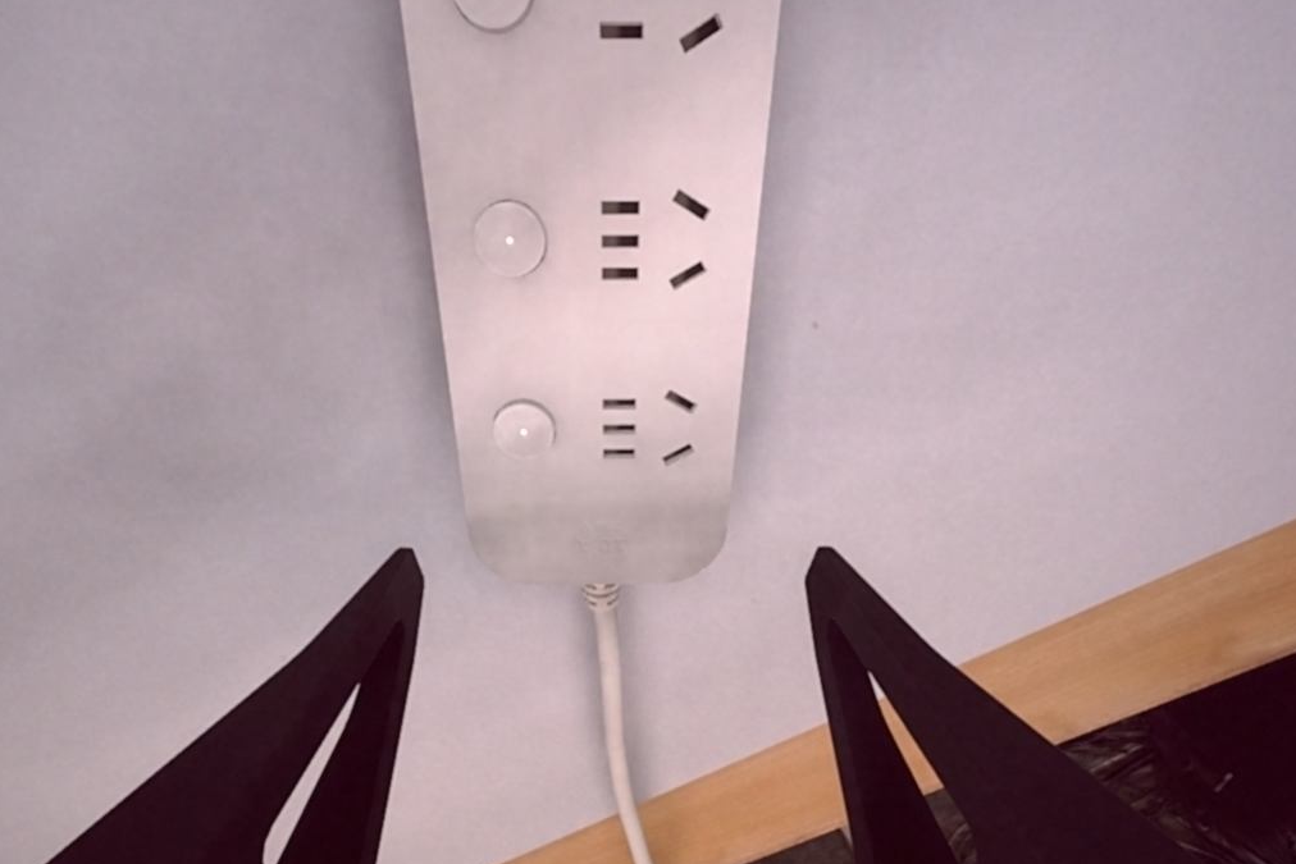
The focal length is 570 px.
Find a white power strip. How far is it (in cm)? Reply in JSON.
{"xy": [594, 423], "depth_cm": 13.4}
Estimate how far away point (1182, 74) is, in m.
0.133
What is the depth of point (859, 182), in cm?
14.1
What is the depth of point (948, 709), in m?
0.083
